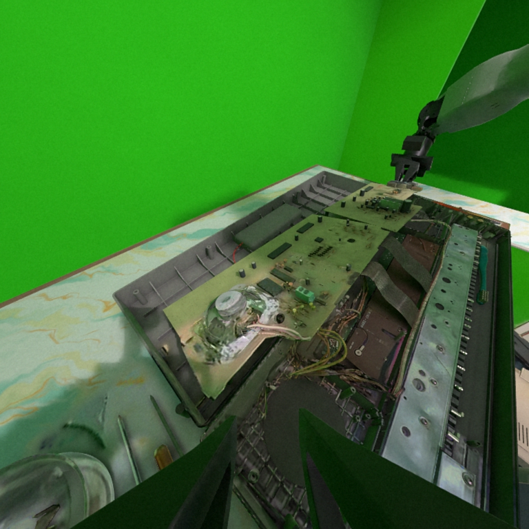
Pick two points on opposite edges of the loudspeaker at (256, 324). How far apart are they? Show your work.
Actual span: about 9.7 cm
Endpoints: (224, 356), (278, 303)
Span in the image = sqrt((278 - 224)^2 + (356 - 303)^2) = 76 px
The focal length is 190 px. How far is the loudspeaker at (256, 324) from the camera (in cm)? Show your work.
Distance = focal length * actual span / span in the image = 190 * 9.7 / 76 = 24.2 cm
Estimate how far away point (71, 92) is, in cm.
39.5
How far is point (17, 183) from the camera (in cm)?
40.6
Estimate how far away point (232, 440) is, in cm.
7.1
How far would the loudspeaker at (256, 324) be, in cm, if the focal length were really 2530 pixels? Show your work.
Distance = focal length * actual span / span in the image = 2530 * 9.7 / 76 = 322.9 cm
